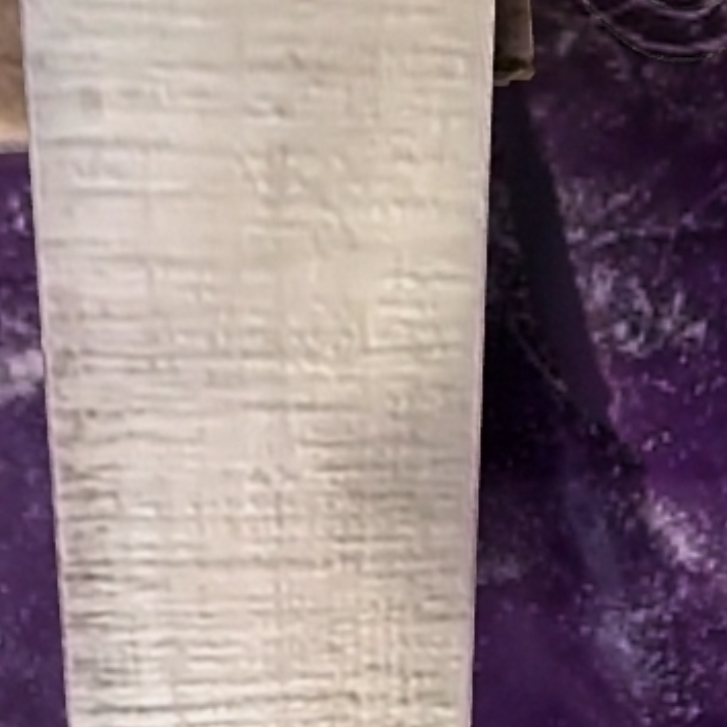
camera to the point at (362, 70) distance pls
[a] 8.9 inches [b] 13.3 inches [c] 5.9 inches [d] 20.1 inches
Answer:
[c]
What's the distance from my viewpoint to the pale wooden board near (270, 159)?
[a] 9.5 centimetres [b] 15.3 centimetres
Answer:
[b]
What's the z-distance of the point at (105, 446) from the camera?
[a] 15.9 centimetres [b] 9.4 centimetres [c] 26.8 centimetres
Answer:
[a]
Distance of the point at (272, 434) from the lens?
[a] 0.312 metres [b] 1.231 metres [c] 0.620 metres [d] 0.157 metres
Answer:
[d]
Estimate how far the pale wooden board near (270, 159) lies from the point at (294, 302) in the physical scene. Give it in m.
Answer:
0.022 metres
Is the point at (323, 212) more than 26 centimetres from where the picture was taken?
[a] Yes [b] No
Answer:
[b]
